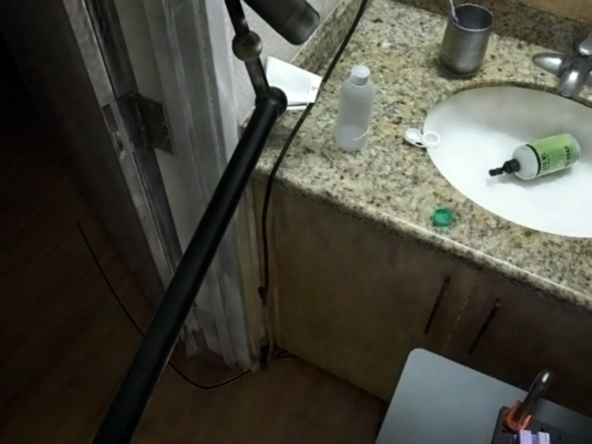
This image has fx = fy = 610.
The distance from the camera to point 27,215 is 80.0 inches.
Measured from the camera, the translucent bottle near 350,124 is 39.8 inches away.
Looking through the camera, the green soap bottle near 540,160 is about 46.2 inches away.
From the grey metal cup near 459,50 to point 304,191 it is 15.9 inches.
Along the camera's viewing axis, the grey metal cup near 459,50 is 44.3 inches out.
